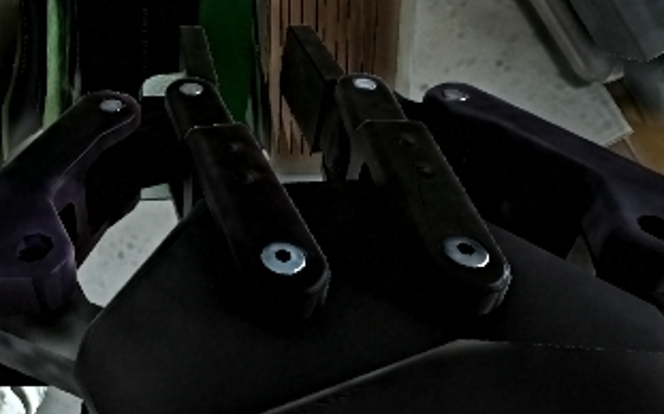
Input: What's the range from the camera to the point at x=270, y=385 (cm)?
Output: 7.2 cm
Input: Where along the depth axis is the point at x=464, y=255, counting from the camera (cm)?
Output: 8.7 cm
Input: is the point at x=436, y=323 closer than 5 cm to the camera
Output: nope
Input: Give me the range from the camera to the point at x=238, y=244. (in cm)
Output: 8.0 cm
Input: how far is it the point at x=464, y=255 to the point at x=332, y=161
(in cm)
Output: 6.0 cm
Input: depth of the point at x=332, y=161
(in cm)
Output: 14.2 cm
